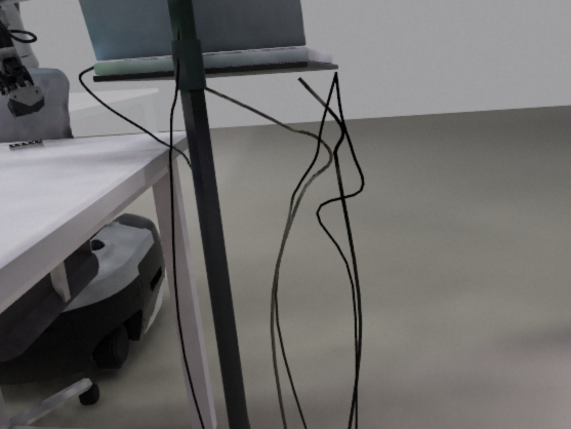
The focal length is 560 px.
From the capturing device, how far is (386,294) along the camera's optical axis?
2.11 m

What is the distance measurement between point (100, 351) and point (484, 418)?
108.9 cm

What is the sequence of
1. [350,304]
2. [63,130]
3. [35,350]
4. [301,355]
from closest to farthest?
[63,130] → [35,350] → [301,355] → [350,304]

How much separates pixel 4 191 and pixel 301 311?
139.9 cm

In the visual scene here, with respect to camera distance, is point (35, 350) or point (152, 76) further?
point (35, 350)

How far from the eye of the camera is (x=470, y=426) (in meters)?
1.31

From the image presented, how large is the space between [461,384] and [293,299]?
0.83 m

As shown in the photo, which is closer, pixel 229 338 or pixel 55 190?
pixel 55 190

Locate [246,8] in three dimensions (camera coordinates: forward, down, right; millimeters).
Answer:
(881, -317, -55)

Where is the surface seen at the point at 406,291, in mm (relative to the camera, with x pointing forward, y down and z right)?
(2104, 302, 474)

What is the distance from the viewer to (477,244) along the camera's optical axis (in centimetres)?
252.4

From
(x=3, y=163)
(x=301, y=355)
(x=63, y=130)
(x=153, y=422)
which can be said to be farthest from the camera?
(x=301, y=355)

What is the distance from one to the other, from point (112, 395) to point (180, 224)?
2.235 feet

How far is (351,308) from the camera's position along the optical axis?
202.1 cm

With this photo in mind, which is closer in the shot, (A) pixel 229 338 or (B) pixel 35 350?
(A) pixel 229 338

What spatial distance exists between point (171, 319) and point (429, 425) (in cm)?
109.1

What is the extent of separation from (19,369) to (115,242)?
434 mm

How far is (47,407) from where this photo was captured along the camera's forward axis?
57.46 inches

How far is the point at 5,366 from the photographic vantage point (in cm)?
162.4

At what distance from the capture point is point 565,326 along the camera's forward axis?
1.70 meters

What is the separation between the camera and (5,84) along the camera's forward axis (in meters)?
1.11

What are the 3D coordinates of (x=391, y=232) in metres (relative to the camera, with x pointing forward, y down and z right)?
(2.829, 0.096, 0.555)

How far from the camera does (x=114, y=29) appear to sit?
94.1cm
